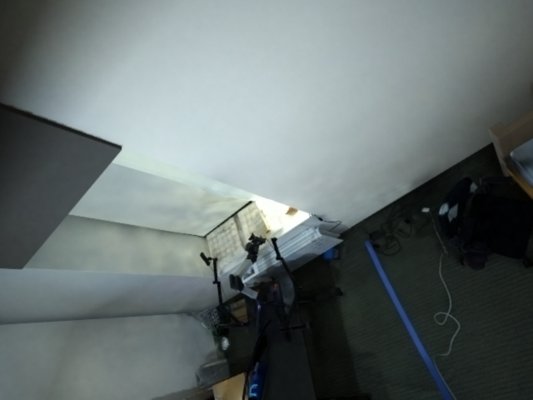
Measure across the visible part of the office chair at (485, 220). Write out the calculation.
Real size ~ 54.9 cm
Edges: (484, 176), (486, 261)
Size in the image = sqrt((486 - 484)**2 + (261 - 176)**2) = 85 px
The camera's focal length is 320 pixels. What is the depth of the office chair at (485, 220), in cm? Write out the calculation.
Distance = focal length * real size / size in the image = 320 * 54.9 / 85 = 206.7 cm
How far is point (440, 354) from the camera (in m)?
2.489
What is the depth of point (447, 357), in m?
2.463
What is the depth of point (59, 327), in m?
2.900
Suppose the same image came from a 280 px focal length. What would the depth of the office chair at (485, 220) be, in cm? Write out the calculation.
Distance = focal length * real size / size in the image = 280 * 54.9 / 85 = 180.8 cm
